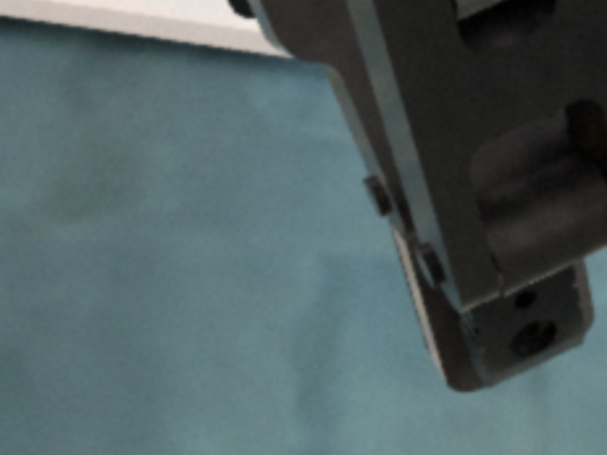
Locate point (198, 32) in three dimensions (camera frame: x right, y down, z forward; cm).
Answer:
(-2.5, -4.7, 44.6)

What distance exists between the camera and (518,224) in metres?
0.194

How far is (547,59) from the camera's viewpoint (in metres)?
0.178

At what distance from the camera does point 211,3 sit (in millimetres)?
447

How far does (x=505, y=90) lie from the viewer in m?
0.178

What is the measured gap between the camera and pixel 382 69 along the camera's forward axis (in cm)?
17.7

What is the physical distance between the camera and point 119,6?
447 millimetres

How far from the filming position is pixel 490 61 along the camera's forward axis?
0.175 meters

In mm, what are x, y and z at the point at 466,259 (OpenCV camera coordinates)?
(17, 3, 191)

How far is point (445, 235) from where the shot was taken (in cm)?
18.8

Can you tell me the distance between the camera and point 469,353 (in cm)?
24.4
